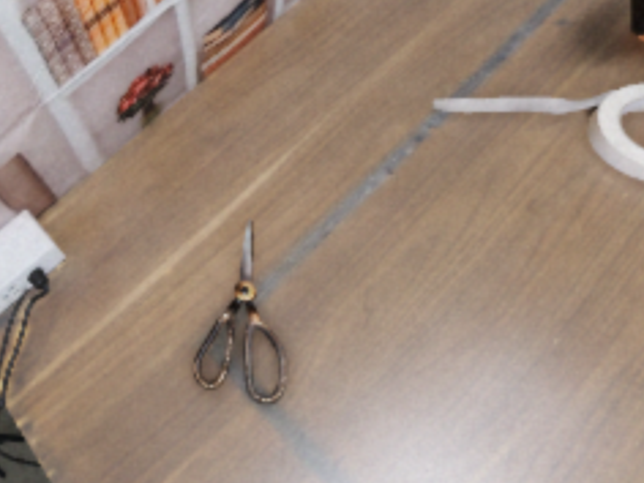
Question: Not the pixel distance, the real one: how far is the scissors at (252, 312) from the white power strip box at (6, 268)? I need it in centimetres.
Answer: 28.8 centimeters.

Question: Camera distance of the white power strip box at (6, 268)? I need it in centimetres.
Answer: 53.4 centimeters.

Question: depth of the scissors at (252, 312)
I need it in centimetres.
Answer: 59.1 centimeters.

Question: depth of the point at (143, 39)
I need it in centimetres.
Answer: 53.5 centimeters.

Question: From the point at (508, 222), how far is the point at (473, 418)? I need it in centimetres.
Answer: 21.4 centimeters.

